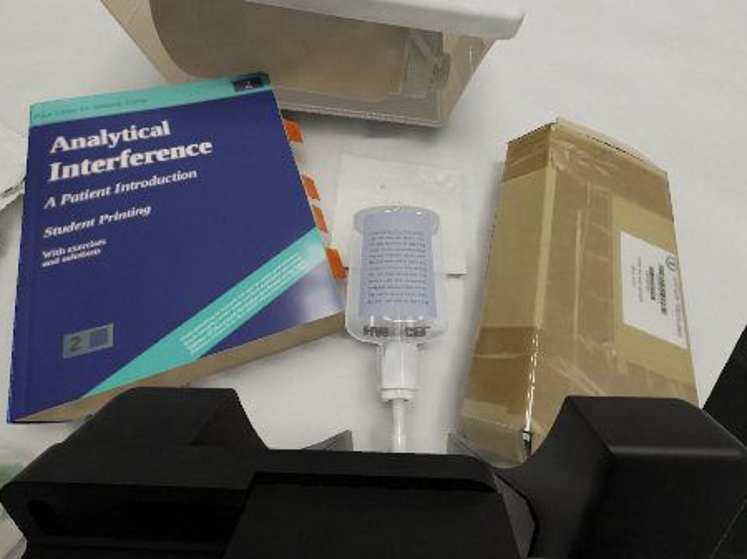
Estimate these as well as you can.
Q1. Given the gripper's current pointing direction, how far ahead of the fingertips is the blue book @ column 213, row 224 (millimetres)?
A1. 98 mm

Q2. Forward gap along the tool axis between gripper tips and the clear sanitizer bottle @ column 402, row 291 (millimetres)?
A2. 79 mm

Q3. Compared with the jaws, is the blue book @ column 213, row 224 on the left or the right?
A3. Left

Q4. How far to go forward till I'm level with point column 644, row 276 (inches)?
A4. 4.2 in

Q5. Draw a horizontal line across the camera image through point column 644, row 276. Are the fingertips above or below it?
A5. Below

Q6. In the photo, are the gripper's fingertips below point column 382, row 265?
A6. Yes

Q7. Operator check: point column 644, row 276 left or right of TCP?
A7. Right

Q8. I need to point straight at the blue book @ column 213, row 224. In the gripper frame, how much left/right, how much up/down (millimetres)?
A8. Left by 132 mm, then up by 80 mm

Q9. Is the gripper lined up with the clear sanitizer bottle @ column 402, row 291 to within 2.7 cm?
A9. No

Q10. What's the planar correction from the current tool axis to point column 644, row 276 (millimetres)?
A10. Right by 177 mm, then up by 42 mm

